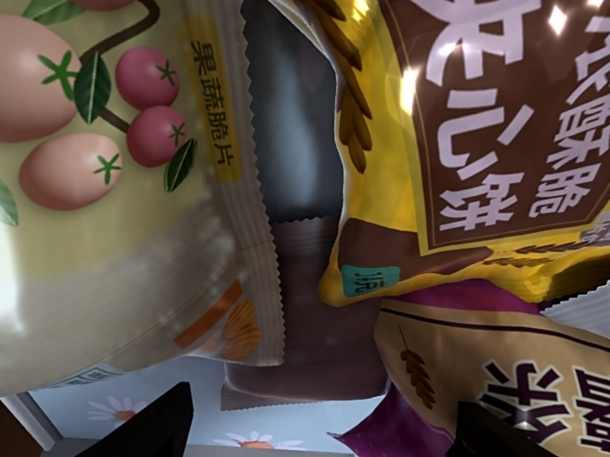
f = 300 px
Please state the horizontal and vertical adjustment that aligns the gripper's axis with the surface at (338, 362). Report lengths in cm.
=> right: 0.9, up: 0.8
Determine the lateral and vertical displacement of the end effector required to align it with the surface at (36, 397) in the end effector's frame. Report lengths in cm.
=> left: 16.0, down: 6.5
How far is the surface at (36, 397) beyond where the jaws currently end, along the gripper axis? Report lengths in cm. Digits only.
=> 5.9
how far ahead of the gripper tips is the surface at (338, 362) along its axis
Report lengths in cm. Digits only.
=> 0.8
